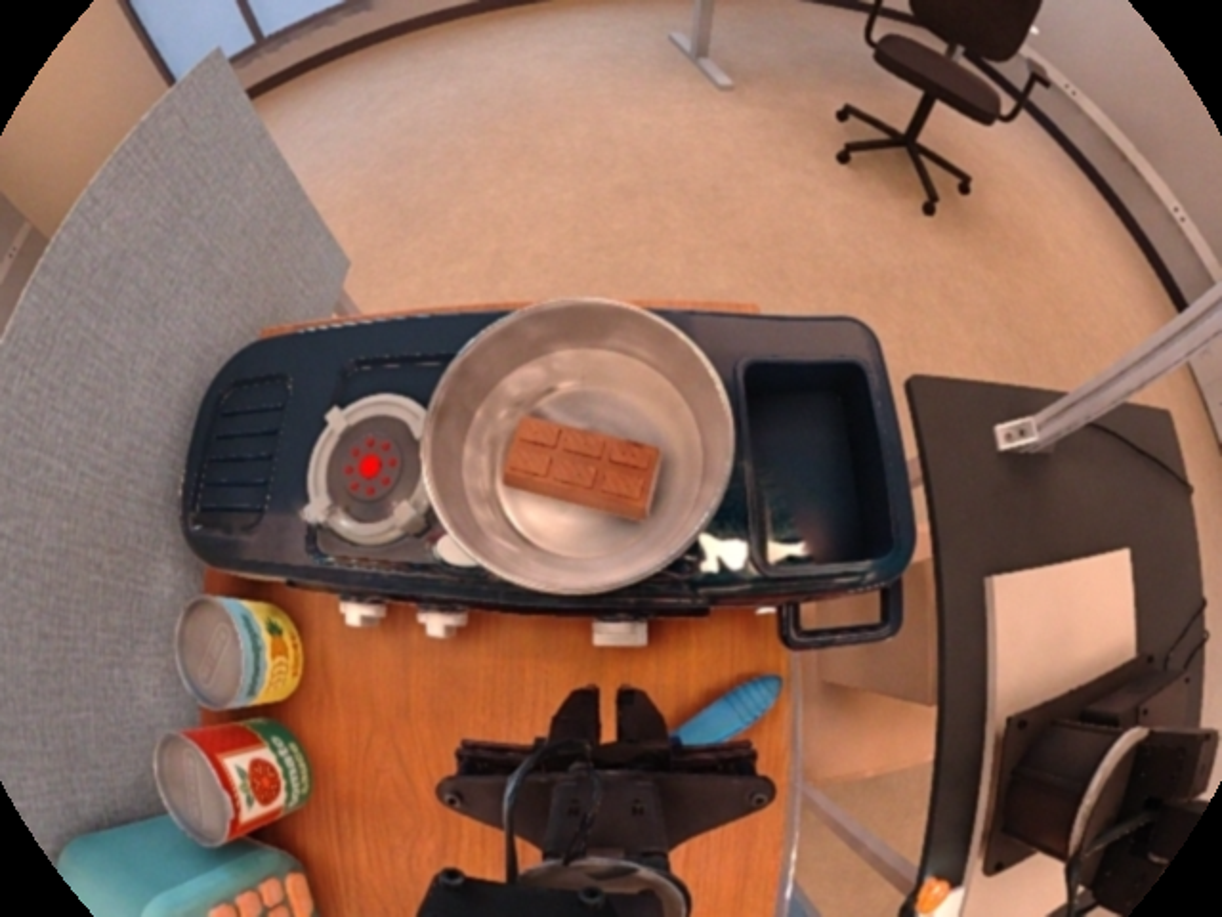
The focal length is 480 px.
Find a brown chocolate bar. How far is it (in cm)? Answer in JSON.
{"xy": [554, 472], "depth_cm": 20.3}
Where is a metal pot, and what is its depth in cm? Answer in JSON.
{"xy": [652, 379], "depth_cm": 21.7}
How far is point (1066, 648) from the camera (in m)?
0.21
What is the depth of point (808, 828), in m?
0.75
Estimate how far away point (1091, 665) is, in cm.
20.6
